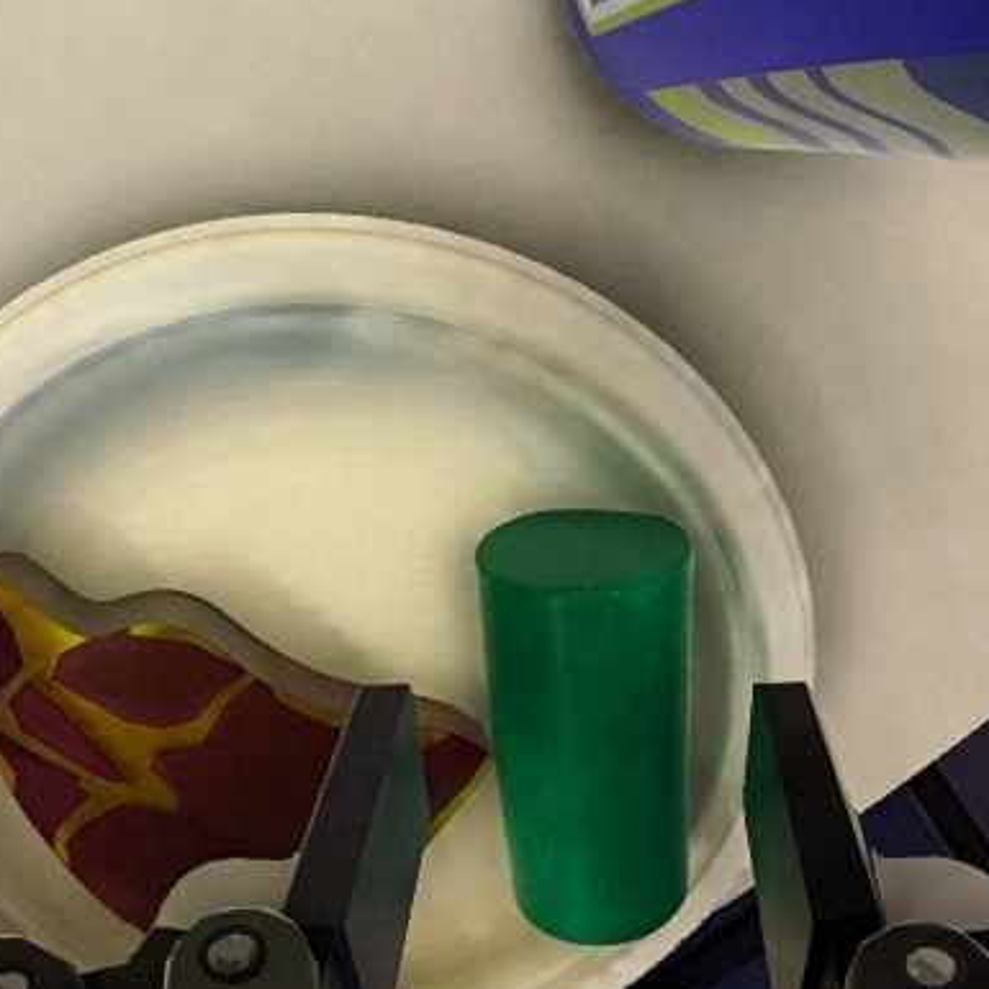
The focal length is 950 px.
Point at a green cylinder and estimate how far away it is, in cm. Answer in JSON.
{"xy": [622, 628], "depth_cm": 11.4}
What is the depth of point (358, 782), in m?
0.088
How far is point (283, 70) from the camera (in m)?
0.104
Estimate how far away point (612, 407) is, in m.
0.118
